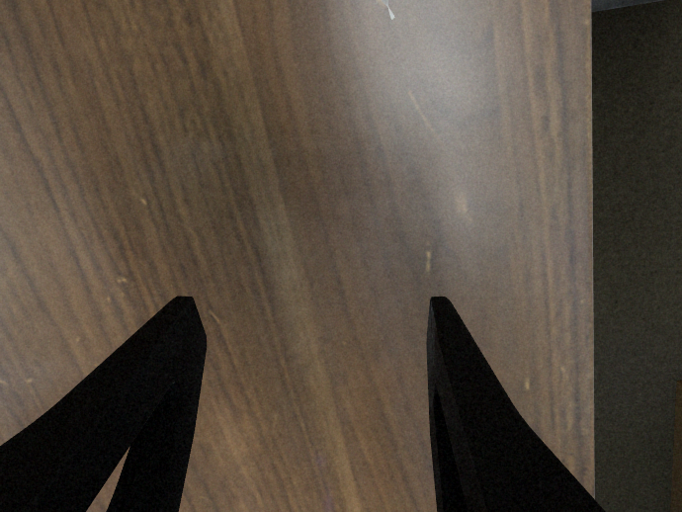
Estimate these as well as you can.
Q: How distant is pixel (131, 181) from the gripper fingertips, in metres?
A: 0.116 m
Q: To center the gripper on pixel (33, 255), go left or right?
A: left
Q: In this picture, how far from the camera is pixel (65, 14), in metres?
A: 0.167 m
Q: Is the gripper's aim off pixel (65, 14) by no more than 0.05 m?
A: no
